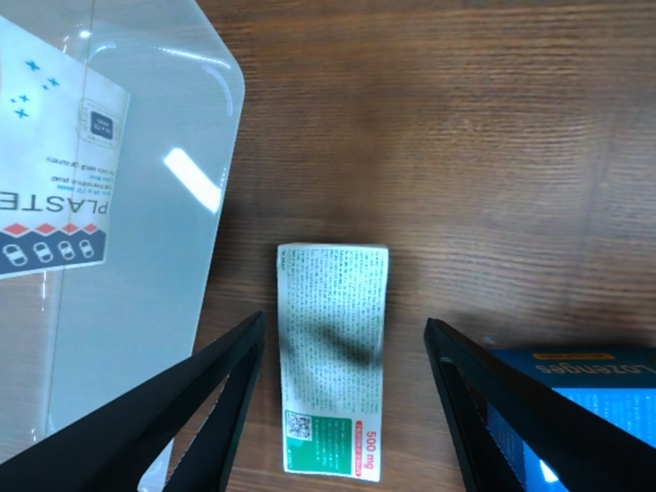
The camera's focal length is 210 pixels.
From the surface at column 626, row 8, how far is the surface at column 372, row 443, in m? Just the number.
0.227
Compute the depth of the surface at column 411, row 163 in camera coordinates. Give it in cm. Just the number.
11.0
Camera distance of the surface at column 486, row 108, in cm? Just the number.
10.3
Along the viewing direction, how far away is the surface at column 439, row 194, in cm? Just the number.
10.9
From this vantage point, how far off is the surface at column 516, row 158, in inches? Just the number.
4.0
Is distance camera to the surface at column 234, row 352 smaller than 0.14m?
yes
